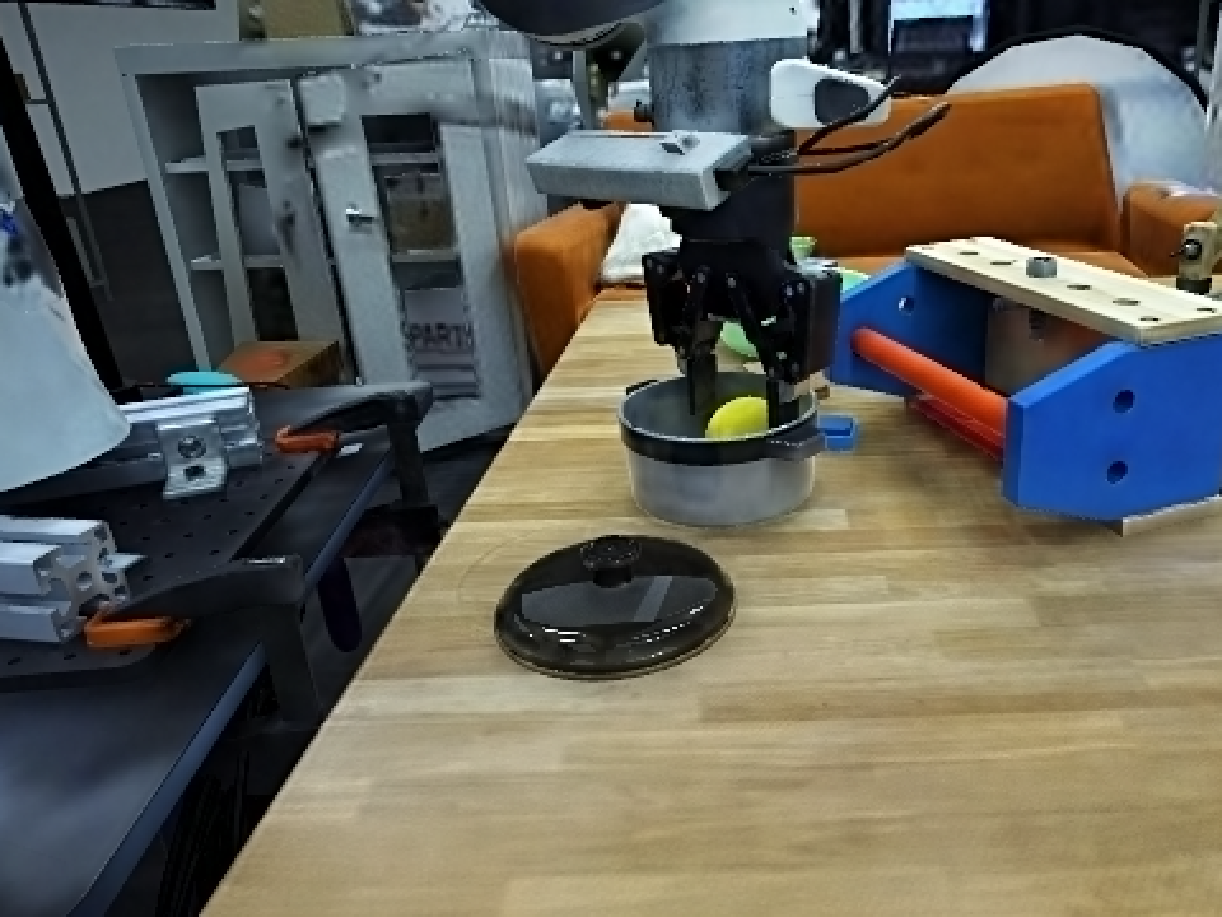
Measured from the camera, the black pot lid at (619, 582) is 19.1 inches away.
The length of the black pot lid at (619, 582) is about 4.8 inches.
